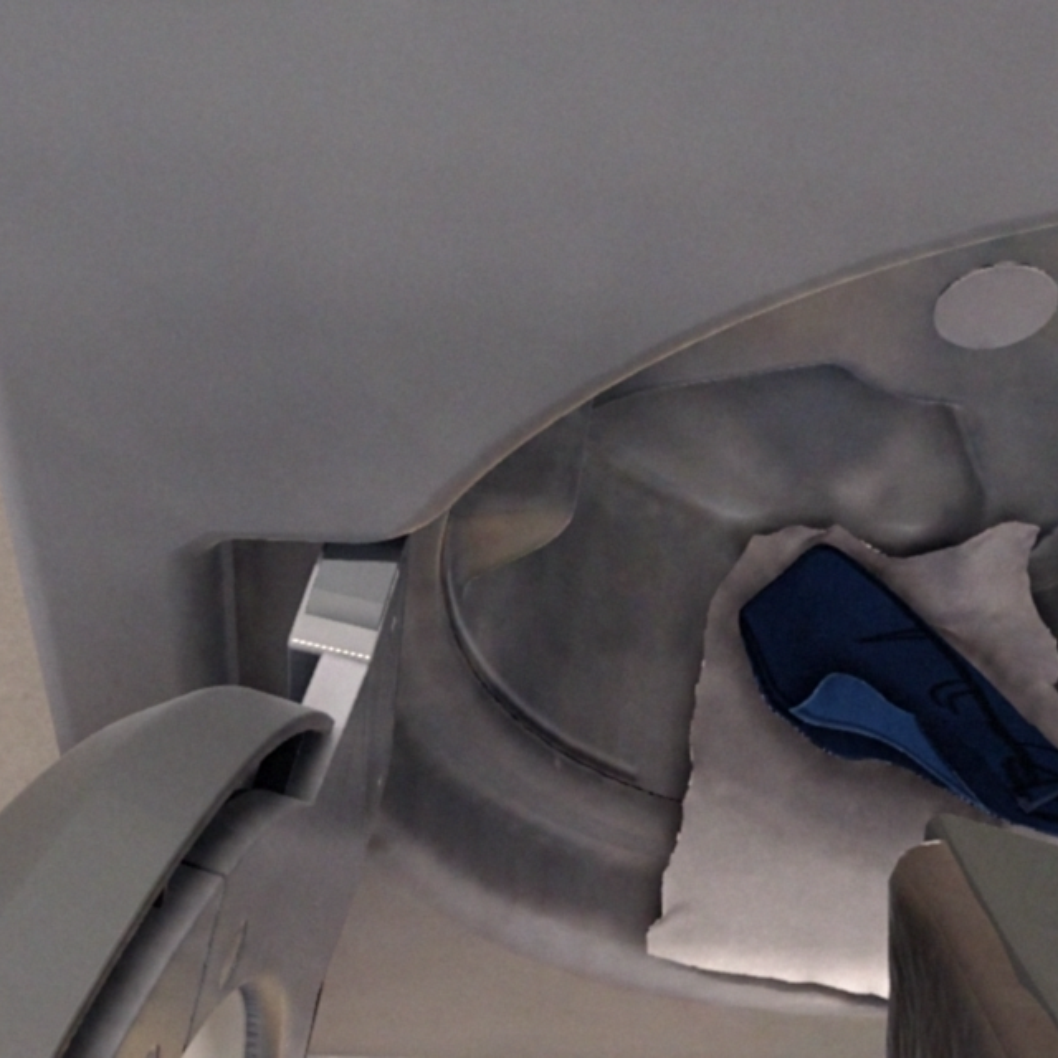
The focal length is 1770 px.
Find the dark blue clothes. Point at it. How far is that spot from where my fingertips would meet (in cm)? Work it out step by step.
Where the fingertips would meet: pixel (377, 976), depth ≈ 9.3 cm
Dark blue clothes: pixel (863, 647), depth ≈ 44.4 cm
Forward = object depth - fingertip depth = 44.4 - 9.3 = 35.1 cm
Right of the fingertips ≈ 10.3 cm
Down from the fingertips ≈ 0.6 cm
Distance = sqrt(forward^2 + right^2 + down^2) = sqrt(35.1^2 + 10.3^2 + 0.6^2) = 36.6 cm
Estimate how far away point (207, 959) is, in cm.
20.0
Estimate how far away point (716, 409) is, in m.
0.422
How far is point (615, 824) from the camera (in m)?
0.401
